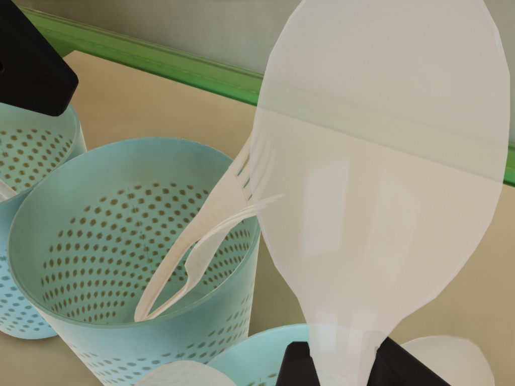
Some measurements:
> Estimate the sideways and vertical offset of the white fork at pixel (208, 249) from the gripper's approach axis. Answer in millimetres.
33 mm to the left, then 36 mm down
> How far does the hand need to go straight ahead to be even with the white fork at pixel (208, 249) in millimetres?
about 101 mm
